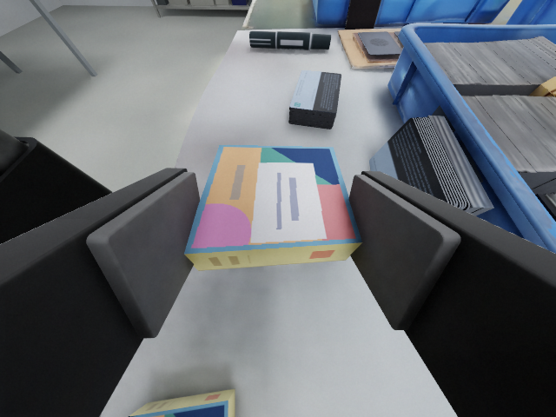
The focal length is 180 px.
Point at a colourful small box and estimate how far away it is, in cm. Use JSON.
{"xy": [258, 229], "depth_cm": 5.7}
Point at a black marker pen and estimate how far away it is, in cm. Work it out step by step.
Position in the image: (324, 41)
Edge pixels: (249, 38), (329, 42)
Span in the image = √((329 - 249)² + (42 - 38)²) = 80 px
Actual span ≈ 13.9 cm
Distance = focal length · actual span / span in the image = 180 · 13.9 / 80 = 31.3 cm
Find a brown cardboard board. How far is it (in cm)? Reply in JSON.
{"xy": [357, 57], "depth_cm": 29.6}
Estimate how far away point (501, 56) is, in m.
0.189
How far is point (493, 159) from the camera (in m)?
0.114
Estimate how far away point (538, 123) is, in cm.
14.0
